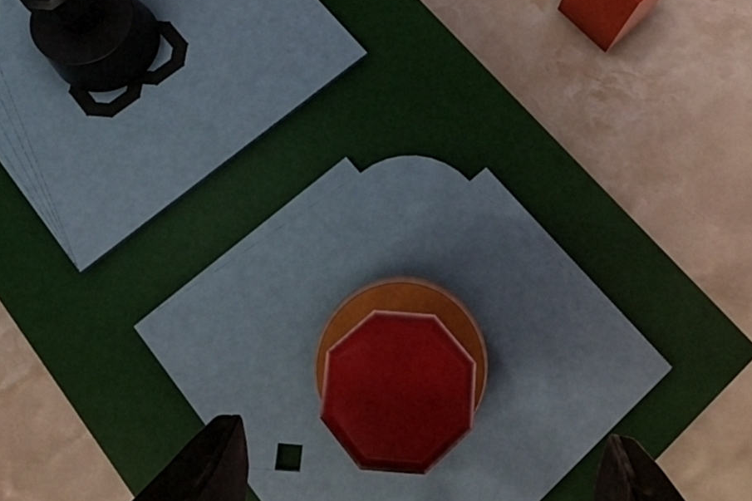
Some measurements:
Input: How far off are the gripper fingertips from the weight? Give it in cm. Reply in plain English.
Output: It's 20.1 cm.
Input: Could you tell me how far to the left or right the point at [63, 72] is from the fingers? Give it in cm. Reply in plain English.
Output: For the point at [63, 72]: 14.7 cm to the left.
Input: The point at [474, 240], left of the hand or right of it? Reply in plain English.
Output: Right for the point at [474, 240].
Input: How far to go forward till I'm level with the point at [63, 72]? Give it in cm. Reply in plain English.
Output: About 15.9 cm.
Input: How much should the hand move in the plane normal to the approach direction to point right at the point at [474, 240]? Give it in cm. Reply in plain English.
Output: The alignment correction needed for the point at [474, 240] in the gripper frame is 1.7 cm to the right and 4.8 cm down.
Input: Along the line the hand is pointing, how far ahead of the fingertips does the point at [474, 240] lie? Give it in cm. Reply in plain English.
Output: 13.1 cm forward.
